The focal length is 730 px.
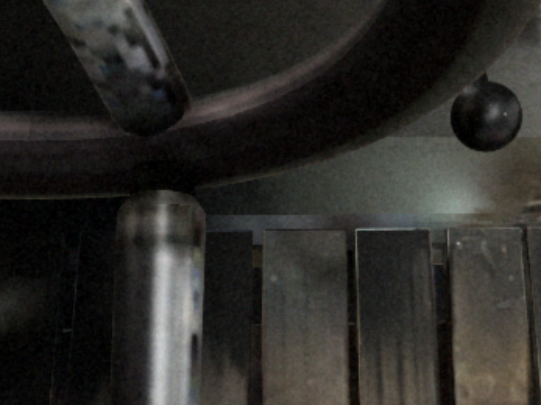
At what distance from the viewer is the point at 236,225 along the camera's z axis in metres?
0.77

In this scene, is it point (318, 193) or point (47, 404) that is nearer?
point (47, 404)

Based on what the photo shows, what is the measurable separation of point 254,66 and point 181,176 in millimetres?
463

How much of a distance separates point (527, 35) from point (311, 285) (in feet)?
1.05

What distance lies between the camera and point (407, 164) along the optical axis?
798 millimetres

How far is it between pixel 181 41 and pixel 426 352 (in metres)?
0.38

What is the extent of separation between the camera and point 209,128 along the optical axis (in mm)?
175

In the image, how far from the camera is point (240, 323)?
726 mm

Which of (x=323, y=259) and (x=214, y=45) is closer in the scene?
(x=214, y=45)

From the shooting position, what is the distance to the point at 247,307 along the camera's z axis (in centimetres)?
73.0

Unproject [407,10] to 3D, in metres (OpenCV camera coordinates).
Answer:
(0.021, -0.030, 0.112)

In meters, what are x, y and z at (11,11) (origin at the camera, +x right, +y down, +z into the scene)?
(-0.187, -0.139, 0.547)

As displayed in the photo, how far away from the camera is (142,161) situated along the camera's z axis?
185 mm

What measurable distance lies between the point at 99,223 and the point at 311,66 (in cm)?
64.9

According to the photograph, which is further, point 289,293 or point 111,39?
point 289,293

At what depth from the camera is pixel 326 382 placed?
71.0 centimetres

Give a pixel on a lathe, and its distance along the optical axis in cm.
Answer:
(427,45), 11.4 cm

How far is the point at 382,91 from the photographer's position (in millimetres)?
134
